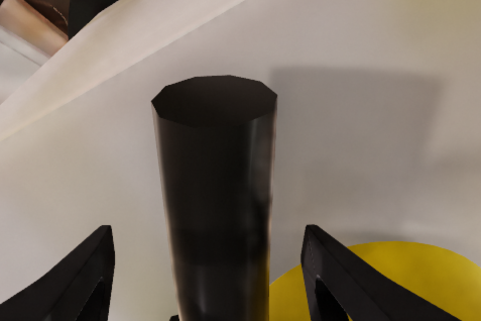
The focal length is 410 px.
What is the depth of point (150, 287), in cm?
16.8
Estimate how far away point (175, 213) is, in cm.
10.1
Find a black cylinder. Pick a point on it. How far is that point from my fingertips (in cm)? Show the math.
Where the fingertips would meet: at (208, 241), depth: about 12.2 cm
Black cylinder: at (215, 198), depth: about 9.4 cm
Ahead = object depth - fingertip depth = 9.4 - 12.2 = -2.8 cm
Right of the fingertips: about 0.1 cm
Down from the fingertips: about -1.7 cm
Total distance = sqrt(ahead^2 + right^2 + down^2) = sqrt((-2.8)^2 + 0.1^2 + (-1.7)^2) = 3.3 cm
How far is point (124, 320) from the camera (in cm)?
17.8
